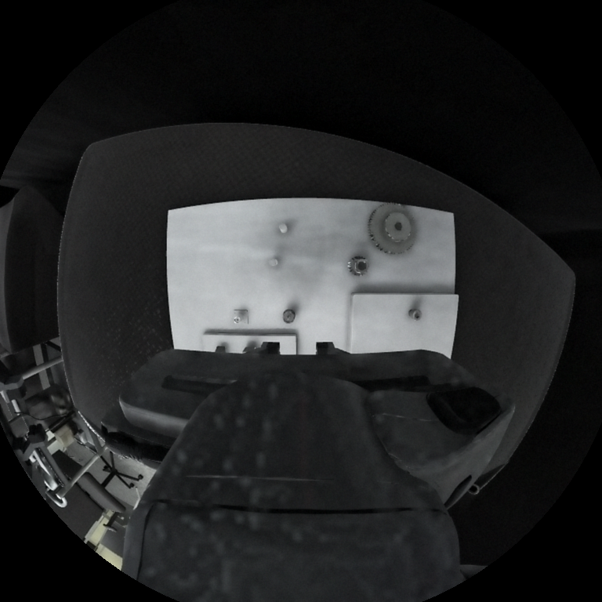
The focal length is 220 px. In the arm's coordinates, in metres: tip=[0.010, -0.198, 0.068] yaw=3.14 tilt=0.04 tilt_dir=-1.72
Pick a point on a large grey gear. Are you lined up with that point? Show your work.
Large grey gear: pixel (384, 230)
Spot straight below the gripper: (298, 329)
Offset right in the picture ≈ 0.097 m
Offset up in the picture ≈ 0.115 m
Picture right, in the arm's axes = (cos(yaw), sin(yaw)) = (cos(3.14), sin(3.14)) = (-1.000, 0.002)
Picture up, in the arm's axes = (-sin(yaw), cos(yaw)) = (-0.002, -1.000)
Move = offset right * picture right + offset up * picture up = 0.097 * (-1.000, 0.002) + 0.115 * (-0.002, -1.000) = (-0.097, -0.115) m
Target = tip + move = (0.010, -0.198) + (-0.097, -0.115) = (-0.087, -0.313) m
Length of the move = sqrt((-0.097)^2 + (-0.115)^2) = 0.150 m
Lined up (within 0.02 m)? 0.150 >= 0.02, so no
